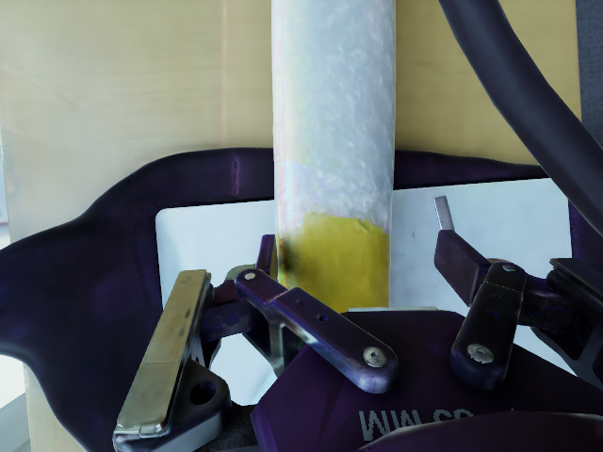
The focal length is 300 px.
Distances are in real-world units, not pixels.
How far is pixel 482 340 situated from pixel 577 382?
22 millimetres

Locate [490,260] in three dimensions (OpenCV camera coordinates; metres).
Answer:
(0.082, 0.015, 0.130)

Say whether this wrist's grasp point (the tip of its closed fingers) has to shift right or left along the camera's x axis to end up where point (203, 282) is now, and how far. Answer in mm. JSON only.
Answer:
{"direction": "left", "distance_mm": 63}

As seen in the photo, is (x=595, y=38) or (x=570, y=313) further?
(x=595, y=38)

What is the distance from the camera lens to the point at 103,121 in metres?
0.230

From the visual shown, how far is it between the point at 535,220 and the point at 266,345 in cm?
21.8

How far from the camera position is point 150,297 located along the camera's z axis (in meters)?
0.202

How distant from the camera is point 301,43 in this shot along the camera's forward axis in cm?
15.4

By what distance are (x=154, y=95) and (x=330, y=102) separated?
0.154 m

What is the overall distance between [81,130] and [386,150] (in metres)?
0.227

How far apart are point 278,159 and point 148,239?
112 mm

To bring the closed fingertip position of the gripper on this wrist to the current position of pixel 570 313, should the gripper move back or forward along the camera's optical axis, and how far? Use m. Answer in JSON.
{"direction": "back", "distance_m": 0.064}

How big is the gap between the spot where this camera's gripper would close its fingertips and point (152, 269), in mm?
137

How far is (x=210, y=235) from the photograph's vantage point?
0.211 meters

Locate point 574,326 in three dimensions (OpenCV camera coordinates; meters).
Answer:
(0.101, 0.037, 0.111)

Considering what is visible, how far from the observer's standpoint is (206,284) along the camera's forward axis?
10.6cm

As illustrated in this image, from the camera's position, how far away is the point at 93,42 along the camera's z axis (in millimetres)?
228

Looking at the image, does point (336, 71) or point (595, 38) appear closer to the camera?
point (336, 71)

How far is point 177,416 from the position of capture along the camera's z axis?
2.50 inches

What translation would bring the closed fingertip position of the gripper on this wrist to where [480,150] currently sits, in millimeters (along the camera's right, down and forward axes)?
(116, -68, 71)

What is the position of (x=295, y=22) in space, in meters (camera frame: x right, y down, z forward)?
(-0.003, -0.105, 0.155)

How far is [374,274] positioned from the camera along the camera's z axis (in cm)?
15.7

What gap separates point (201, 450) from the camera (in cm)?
6.5

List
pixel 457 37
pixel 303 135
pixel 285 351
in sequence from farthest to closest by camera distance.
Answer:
pixel 303 135 > pixel 285 351 > pixel 457 37

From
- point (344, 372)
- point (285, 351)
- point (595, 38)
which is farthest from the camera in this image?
point (595, 38)

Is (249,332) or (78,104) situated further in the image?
(78,104)

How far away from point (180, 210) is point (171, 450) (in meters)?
0.169
